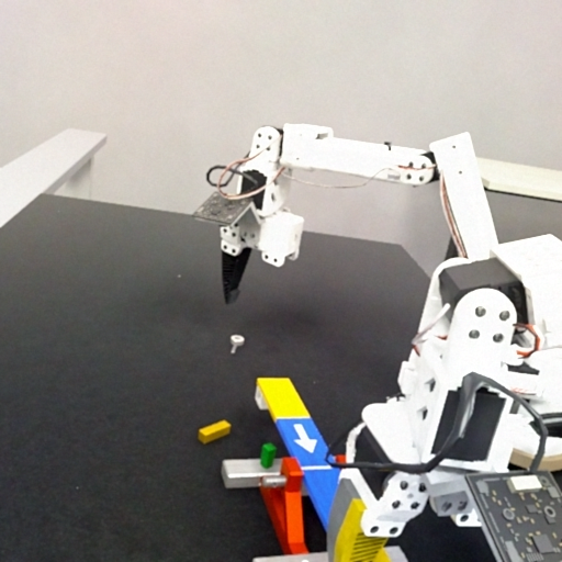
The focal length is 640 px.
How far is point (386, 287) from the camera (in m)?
0.922
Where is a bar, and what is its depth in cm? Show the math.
Location: (240, 479)
Edge pixels: (251, 460), (252, 487)
Size in the image = √((252 - 251)² + (487 - 460)²) = 27 px
Physical size ≈ 1.9 cm
Depth = focal length · physical size / size in the image = 640 · 1.9 / 27 = 45.0 cm
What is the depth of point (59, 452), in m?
0.453
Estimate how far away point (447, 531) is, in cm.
44.5
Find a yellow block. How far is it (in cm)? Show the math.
Location: (213, 435)
Edge pixels: (198, 438), (230, 425)
Size in the image = √((230 - 198)² + (438 - 425)²) = 35 px
Physical size ≈ 2.7 cm
Depth = focal length · physical size / size in the image = 640 · 2.7 / 35 = 49.4 cm
